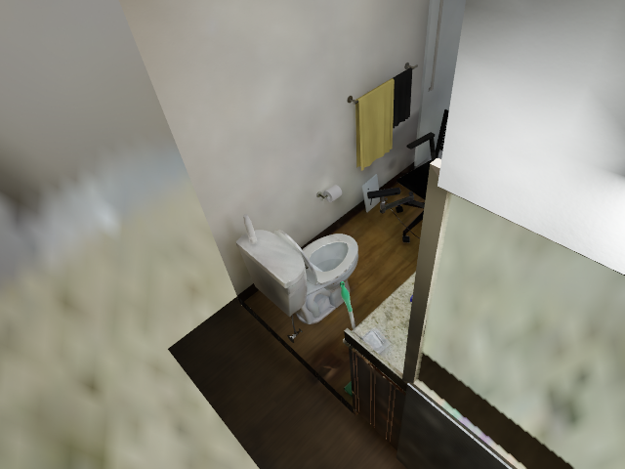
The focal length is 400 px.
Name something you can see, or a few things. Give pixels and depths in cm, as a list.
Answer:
- toilet seat [328,277]: 255.6 cm
- clear plastic packet [374,339]: 177.3 cm
- toilet tank lid [273,247]: 228.3 cm

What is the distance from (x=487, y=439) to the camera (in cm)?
133.6

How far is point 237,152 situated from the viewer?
231.7 centimetres

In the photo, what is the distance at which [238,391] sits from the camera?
8.340 feet

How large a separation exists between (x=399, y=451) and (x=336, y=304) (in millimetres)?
1050

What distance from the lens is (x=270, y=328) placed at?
108.12 inches

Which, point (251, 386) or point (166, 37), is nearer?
point (166, 37)

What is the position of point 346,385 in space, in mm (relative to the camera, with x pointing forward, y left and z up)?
(2498, -208, -932)

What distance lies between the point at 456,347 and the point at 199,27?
5.556 ft

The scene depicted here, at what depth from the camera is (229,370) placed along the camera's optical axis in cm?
264.5

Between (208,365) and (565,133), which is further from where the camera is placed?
(208,365)

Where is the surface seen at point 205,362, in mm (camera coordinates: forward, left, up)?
(2707, 716, -853)

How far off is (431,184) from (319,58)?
1815 mm

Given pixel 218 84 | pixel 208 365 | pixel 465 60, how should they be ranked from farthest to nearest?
pixel 208 365 → pixel 218 84 → pixel 465 60

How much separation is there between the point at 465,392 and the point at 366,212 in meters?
2.38

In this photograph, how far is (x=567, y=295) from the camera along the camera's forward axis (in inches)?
30.49

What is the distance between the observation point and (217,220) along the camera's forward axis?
2456 millimetres

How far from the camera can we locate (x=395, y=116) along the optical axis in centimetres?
308.1
